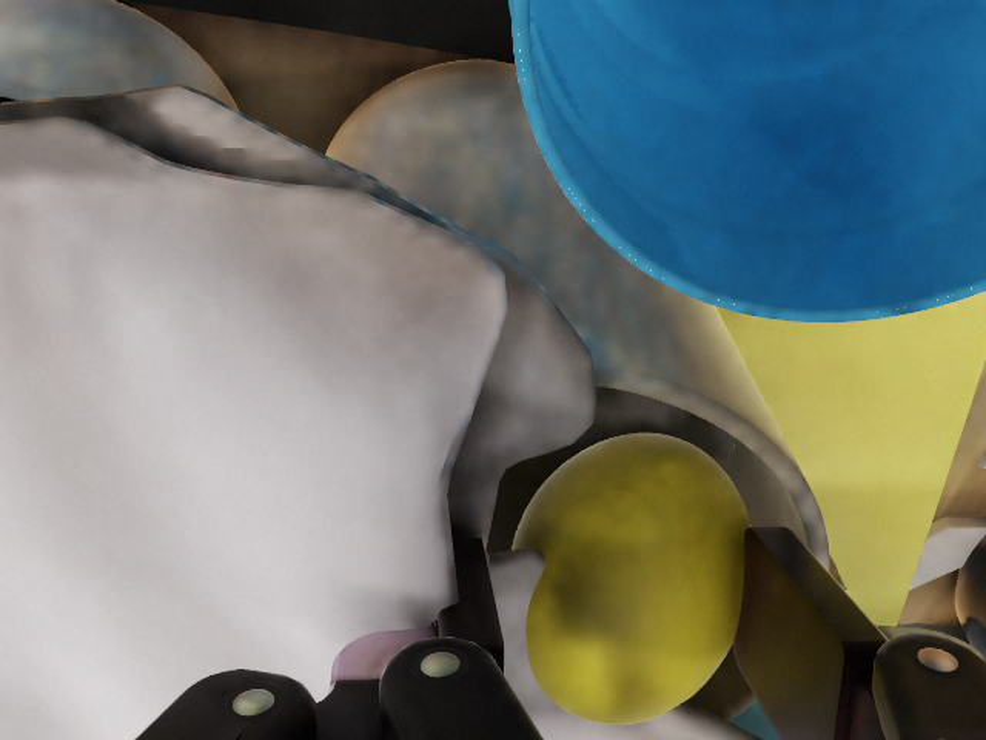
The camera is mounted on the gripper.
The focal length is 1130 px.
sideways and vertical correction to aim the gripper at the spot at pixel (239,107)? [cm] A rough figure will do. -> left 6 cm, then up 6 cm
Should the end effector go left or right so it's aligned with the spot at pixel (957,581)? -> right
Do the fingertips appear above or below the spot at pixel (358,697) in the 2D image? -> above
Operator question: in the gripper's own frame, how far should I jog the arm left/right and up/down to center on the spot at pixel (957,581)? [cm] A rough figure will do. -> right 14 cm, then down 8 cm
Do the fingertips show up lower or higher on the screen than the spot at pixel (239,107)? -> lower
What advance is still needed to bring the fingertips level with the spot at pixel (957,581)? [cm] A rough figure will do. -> about 16 cm
